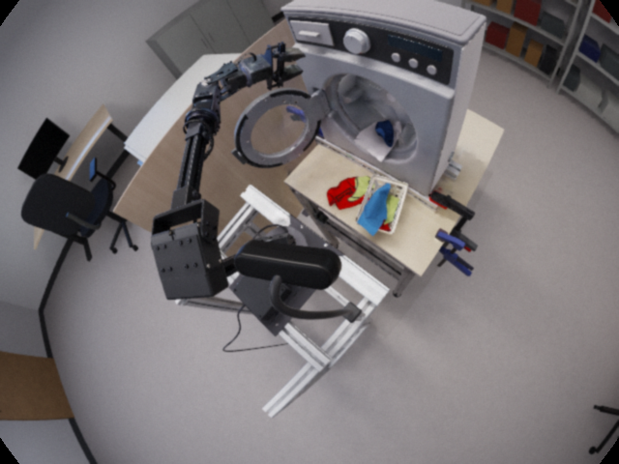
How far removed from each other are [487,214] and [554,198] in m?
0.597

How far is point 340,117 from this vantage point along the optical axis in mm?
638

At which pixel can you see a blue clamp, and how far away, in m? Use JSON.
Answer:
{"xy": [453, 259], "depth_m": 0.646}

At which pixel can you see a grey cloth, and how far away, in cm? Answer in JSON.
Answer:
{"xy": [373, 145], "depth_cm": 63.3}

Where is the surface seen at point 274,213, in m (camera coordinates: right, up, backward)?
(-0.093, 0.049, -0.666)

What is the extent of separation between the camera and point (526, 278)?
106.8cm

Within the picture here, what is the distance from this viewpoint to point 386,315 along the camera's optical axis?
124.5 centimetres

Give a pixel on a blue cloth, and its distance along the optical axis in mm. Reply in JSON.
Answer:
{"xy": [375, 211], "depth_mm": 634}

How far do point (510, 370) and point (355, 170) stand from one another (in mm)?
1337

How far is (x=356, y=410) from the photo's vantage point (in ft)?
3.618

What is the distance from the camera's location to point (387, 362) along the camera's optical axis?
3.794 feet

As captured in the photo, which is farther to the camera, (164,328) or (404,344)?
(164,328)

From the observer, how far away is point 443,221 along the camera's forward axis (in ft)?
2.027

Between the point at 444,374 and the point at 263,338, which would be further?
the point at 263,338

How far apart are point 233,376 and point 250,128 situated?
55.28 inches

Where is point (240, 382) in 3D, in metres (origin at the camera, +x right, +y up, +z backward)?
(-0.413, -0.897, -1.309)

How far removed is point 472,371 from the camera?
3.300ft

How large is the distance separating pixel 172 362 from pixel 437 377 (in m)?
1.680

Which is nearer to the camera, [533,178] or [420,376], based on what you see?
[420,376]

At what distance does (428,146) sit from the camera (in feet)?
1.471

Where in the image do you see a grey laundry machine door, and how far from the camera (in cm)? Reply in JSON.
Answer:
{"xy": [287, 126], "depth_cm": 58.7}

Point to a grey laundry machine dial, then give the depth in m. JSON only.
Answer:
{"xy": [355, 44], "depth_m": 0.343}
